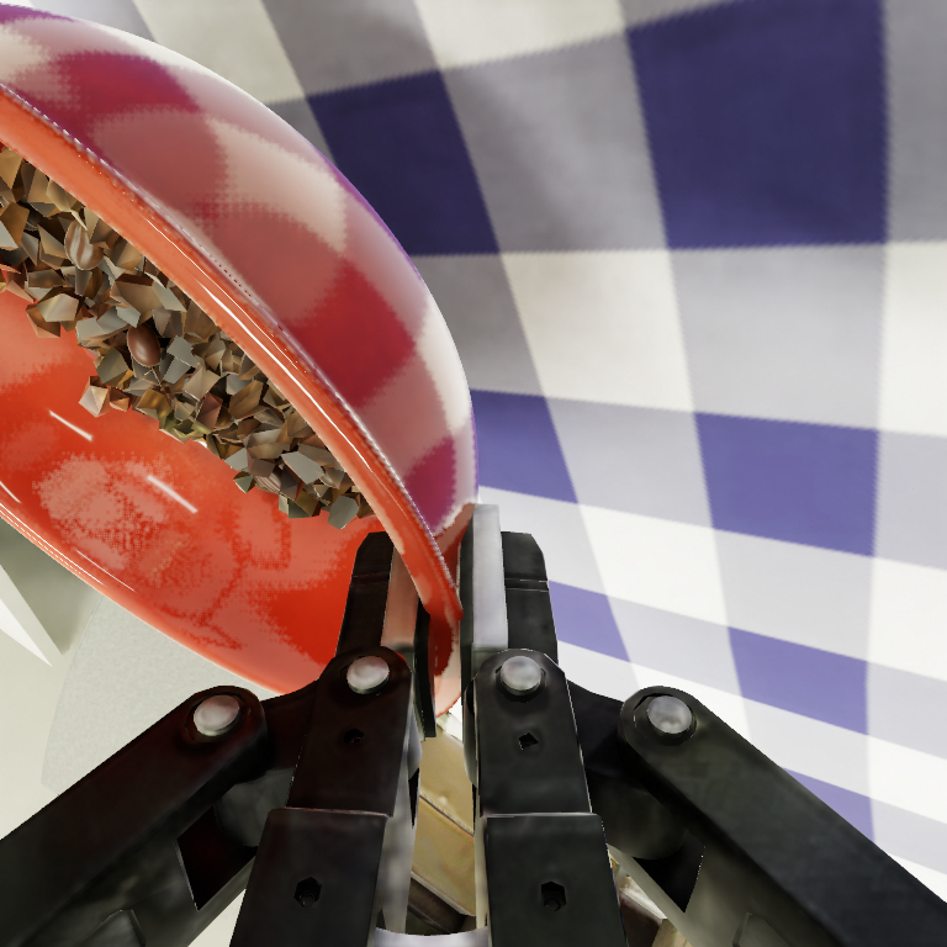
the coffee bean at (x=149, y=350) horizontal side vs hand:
Left
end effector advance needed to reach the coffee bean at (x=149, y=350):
4.3 centimetres
